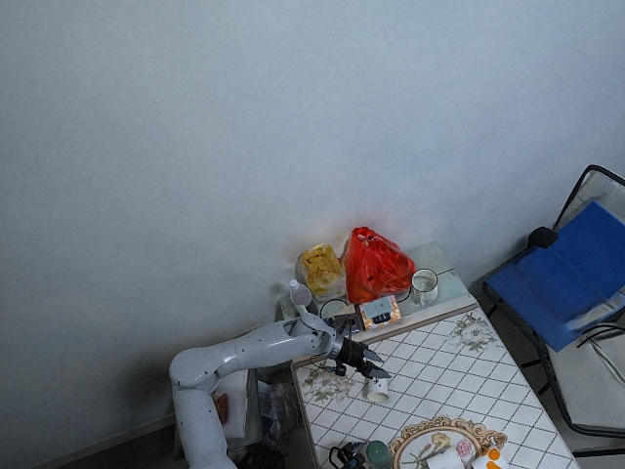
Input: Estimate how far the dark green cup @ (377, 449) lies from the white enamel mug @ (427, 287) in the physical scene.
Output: Roughly 0.62 m.
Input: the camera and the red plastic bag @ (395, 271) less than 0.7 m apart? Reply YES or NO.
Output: NO
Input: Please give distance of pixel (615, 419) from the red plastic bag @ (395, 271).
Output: Best guess: 0.89 m.
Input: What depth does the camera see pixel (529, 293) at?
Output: It's roughly 1.77 m from the lens.
